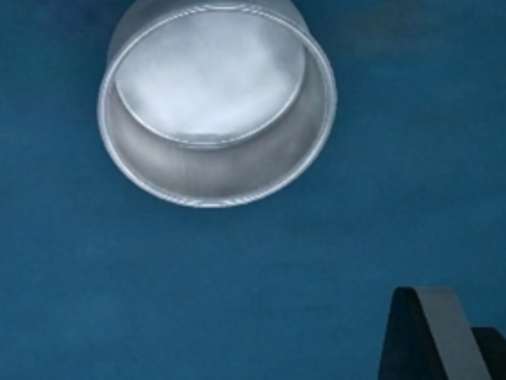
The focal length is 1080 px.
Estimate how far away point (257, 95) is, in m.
0.252
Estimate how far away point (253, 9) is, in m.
0.216
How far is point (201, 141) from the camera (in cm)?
25.9
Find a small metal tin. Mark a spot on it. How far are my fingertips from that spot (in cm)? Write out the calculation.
Where the fingertips would meet: at (104, 321), depth ≈ 15.1 cm
Small metal tin: at (225, 113), depth ≈ 25.4 cm
Ahead = object depth - fingertip depth = 25.4 - 15.1 = 10.3 cm
Right of the fingertips ≈ 2.8 cm
Down from the fingertips ≈ -3.6 cm
Straight-line distance = sqrt(ahead^2 + right^2 + down^2) = sqrt(10.3^2 + 2.8^2 + (-3.6)^2) = 11.3 cm
